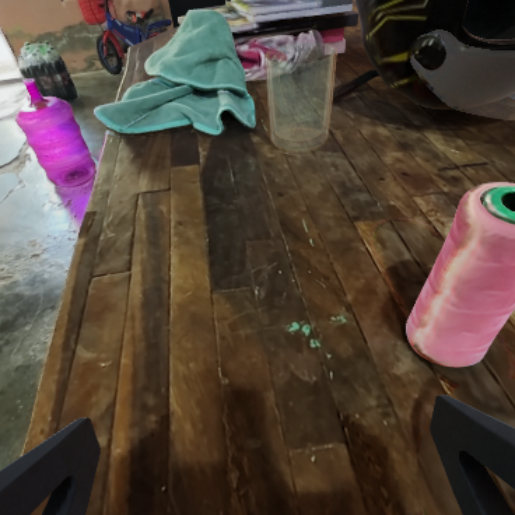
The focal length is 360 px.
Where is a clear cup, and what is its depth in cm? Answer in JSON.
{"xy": [297, 122], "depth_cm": 42.4}
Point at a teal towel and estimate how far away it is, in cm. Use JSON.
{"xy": [200, 49], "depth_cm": 54.1}
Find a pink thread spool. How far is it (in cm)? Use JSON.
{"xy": [476, 305], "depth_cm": 19.5}
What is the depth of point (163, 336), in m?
0.279
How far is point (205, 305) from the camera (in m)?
0.297
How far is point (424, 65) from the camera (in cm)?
37.6
